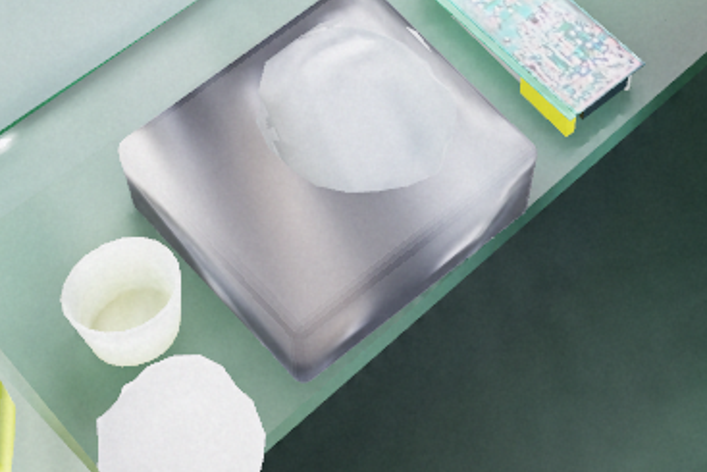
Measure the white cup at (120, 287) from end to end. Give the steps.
Real size ≈ 7.9 cm
Opposite edges: (92, 252), (168, 346)
Apparent size = √((168 − 92)² + (346 − 252)²) = 121 px
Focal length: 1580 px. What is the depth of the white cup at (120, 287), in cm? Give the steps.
Depth = focal length × real size / apparent size = 1580 × 7.9 / 121 = 103.2 cm
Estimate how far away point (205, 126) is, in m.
1.00
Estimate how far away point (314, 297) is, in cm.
96.5
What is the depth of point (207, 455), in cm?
92.5
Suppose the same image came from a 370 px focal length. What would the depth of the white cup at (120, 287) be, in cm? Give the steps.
Depth = focal length × real size / apparent size = 370 × 7.9 / 121 = 24.2 cm
